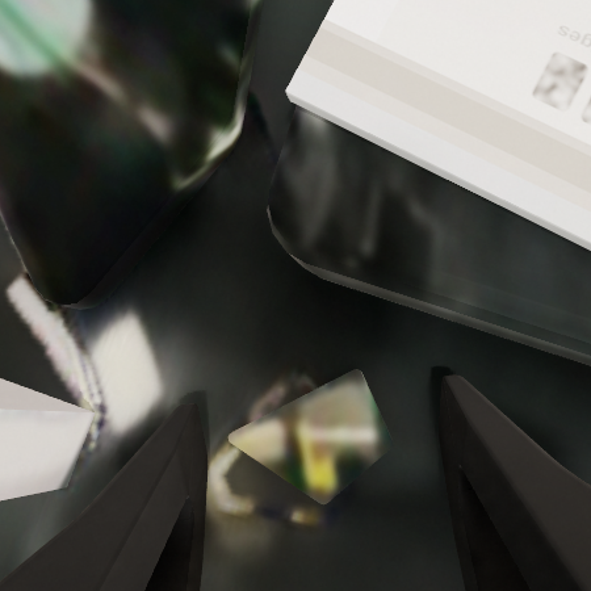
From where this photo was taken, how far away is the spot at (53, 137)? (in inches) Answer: 4.8 in or so.
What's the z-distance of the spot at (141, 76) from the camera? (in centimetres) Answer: Close to 12.0 cm.
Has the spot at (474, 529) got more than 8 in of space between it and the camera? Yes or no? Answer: No.
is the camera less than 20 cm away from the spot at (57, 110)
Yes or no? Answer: Yes.
